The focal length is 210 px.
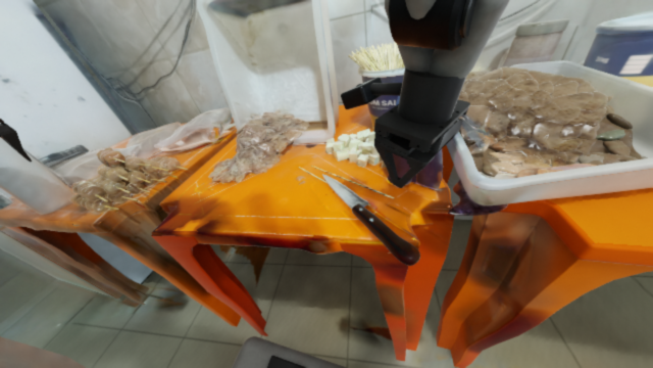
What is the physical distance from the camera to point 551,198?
0.334 m

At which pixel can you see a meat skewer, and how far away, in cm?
(84, 191), 54.3 cm

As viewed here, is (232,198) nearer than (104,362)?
Yes

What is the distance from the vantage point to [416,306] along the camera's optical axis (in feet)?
1.864

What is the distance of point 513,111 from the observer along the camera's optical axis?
46.4cm

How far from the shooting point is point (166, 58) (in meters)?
1.004

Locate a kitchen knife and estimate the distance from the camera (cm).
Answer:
(361, 214), 36.4 cm

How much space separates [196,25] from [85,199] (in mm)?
791

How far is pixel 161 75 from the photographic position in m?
1.068

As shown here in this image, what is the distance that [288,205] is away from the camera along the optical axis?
1.452 ft

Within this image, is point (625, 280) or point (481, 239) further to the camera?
point (625, 280)

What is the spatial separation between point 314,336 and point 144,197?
81.4 centimetres

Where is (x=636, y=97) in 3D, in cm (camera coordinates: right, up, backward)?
(61.1, 17.0, -40.5)

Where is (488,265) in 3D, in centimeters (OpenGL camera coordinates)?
(37.0, -18.5, -46.9)

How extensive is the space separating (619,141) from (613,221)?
0.217 metres

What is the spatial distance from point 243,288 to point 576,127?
110.5 centimetres

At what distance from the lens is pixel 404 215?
368 mm

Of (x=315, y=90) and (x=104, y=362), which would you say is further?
(x=104, y=362)

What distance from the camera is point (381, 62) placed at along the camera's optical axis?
0.596 meters
